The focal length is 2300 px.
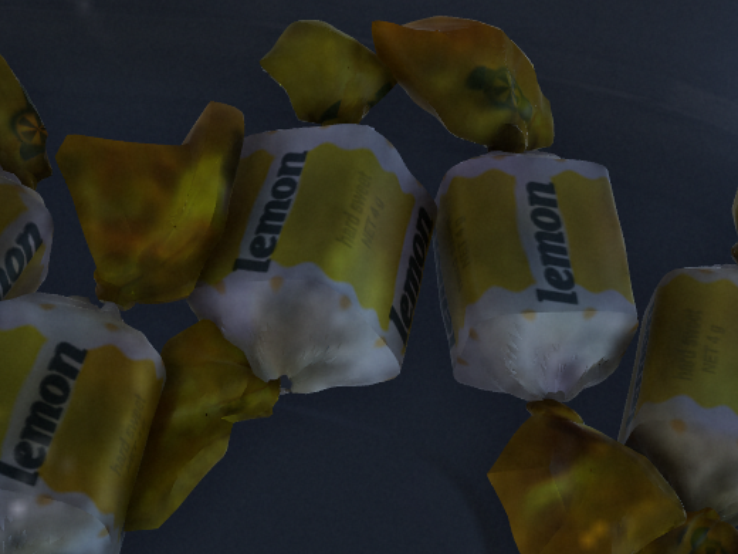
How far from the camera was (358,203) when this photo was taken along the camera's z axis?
0.191m

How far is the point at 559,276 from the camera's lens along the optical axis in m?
0.192

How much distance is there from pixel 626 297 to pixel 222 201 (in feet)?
0.113

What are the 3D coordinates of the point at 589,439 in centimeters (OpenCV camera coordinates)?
(1.8, 1.3, 18.7)

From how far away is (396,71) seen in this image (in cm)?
20.6

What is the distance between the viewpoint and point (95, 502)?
0.175 meters

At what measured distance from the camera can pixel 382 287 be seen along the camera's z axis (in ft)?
0.622

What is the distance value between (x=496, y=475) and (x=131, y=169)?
4.0cm

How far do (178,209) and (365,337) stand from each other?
0.75 inches

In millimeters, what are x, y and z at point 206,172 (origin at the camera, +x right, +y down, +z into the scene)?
(-14, -9, 191)

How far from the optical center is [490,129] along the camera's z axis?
0.673 ft

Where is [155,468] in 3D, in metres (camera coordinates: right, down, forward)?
(-0.017, 0.015, 0.183)

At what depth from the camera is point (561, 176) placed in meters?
0.198

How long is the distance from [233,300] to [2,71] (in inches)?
1.19

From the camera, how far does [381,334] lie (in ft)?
0.617

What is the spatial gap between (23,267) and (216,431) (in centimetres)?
2.1

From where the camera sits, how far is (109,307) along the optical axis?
18.9 centimetres
